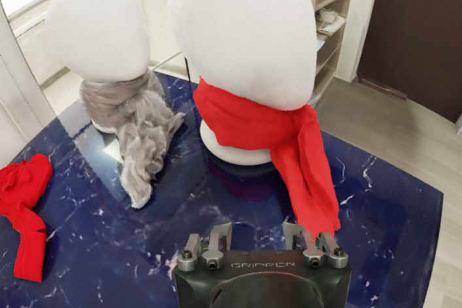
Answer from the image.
Input: State the lateral offset of the grey scarf at column 148, row 118 with respect to the gripper tips.
A. right 7 inches
B. left 7 inches
Output: B.
Input: Find the left/right offset of the red scarf at column 236, row 114 relative to the tips of the gripper.
A. right 1 inch
B. left 1 inch
Output: B.
Input: How far does the bright red scarf at column 21, row 184 sit from the gripper fingertips?
A. 17 inches
B. 25 inches
Output: A.
Input: What's the planar correction from the current tool axis to the spot at pixel column 168, row 151?
A. left 6 inches, then down 3 inches
B. left 6 inches, then up 3 inches
C. right 6 inches, then up 3 inches
D. right 6 inches, then down 3 inches
Output: B.
